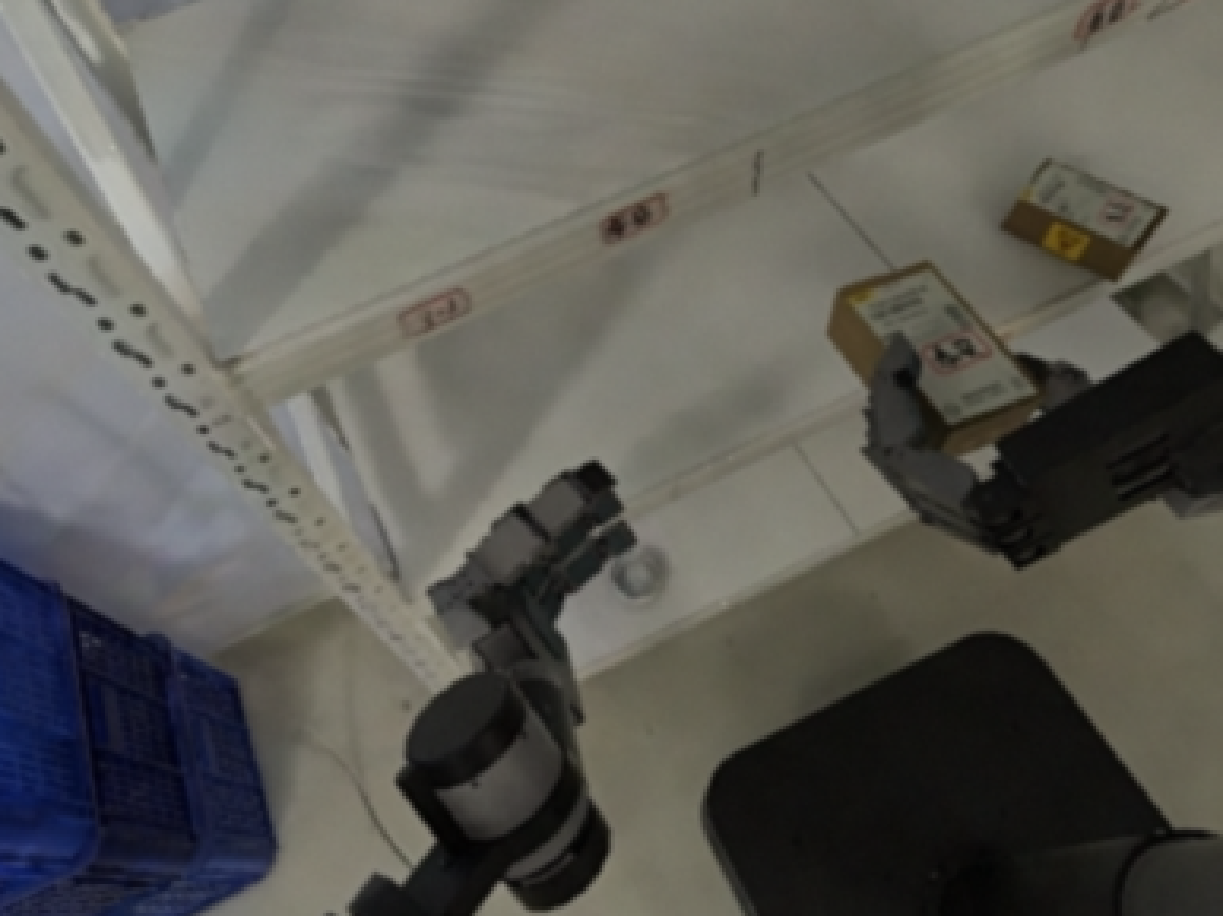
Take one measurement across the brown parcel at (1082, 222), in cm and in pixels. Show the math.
Physical span ≈ 10.0 cm
Edge pixels: (1066, 259), (1101, 180)
Apparent span = √((1101 - 1066)² + (259 - 180)²) = 86 px
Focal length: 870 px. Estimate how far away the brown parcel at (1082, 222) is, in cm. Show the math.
Depth = focal length · physical span / apparent span = 870 · 10.0 / 86 = 101.2 cm
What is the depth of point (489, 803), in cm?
42.4
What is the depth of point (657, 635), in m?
1.490
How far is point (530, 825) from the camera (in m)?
0.426
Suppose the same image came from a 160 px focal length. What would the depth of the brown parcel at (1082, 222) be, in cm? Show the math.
Depth = focal length · physical span / apparent span = 160 · 10.0 / 86 = 18.6 cm
